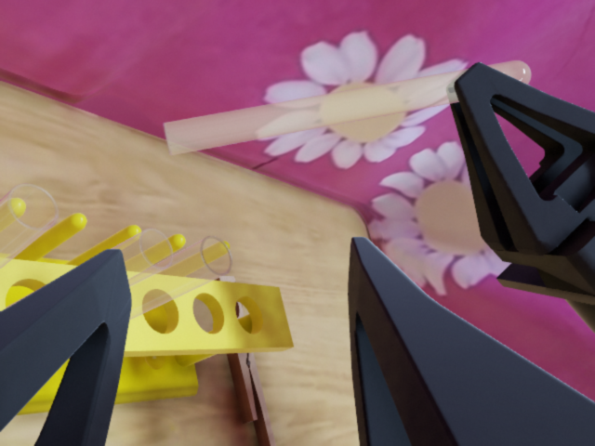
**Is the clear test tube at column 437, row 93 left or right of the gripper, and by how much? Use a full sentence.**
To be in line with the clear test tube at column 437, row 93, the fingertips should slide 0.071 meters to the right.

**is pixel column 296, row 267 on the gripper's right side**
Yes

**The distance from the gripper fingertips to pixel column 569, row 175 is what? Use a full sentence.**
Measured from the fingertips, pixel column 569, row 175 is 0.180 meters away.

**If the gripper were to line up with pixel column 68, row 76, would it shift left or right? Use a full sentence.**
In the photo, pixel column 68, row 76 is found to the left of the gripper.

